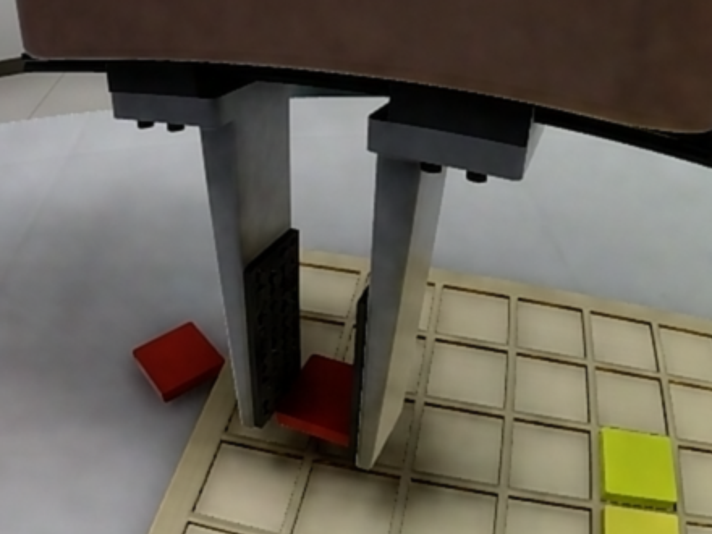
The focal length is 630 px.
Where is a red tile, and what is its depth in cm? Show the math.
Pixel: (159, 363)
Opposite edges: (147, 377), (211, 343)
Span in the image = √((211 - 147)² + (377 - 343)²) = 72 px
True span ≈ 2.6 cm
Distance = focal length × true span / span in the image = 630 × 2.6 / 72 = 22.8 cm
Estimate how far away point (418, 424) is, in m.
0.194
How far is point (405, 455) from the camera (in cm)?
18.7
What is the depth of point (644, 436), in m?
0.184
